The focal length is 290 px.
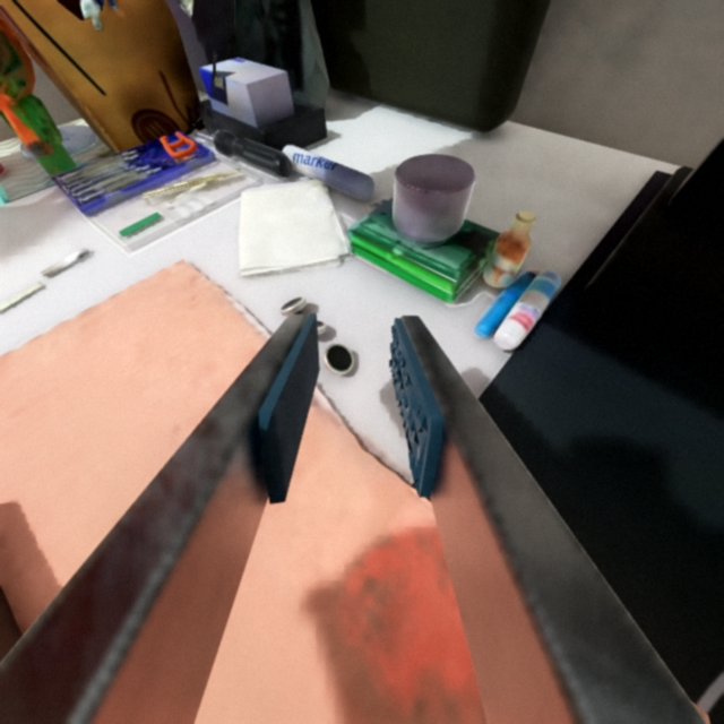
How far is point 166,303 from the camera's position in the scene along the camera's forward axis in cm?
17.4

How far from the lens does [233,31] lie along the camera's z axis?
29.5 centimetres

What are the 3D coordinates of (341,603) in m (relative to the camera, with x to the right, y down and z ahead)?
(-0.007, 0.080, 0.096)

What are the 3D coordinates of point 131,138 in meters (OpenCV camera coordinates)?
(-0.252, -0.245, 0.317)

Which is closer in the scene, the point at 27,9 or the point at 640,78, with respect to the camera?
the point at 27,9

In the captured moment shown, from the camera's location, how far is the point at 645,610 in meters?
0.094

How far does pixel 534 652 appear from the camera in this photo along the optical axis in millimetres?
22

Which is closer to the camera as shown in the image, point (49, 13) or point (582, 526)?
point (582, 526)

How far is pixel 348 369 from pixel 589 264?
17.0 centimetres

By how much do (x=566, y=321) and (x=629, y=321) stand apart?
0.034 m

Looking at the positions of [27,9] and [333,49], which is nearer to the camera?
[27,9]

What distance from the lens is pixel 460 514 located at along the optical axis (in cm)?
3.7

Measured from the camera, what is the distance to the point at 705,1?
22.2 cm

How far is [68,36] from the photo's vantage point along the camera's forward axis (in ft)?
0.770

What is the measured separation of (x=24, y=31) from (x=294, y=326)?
1.202 ft

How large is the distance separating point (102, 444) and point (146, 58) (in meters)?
0.363

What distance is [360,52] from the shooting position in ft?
1.054
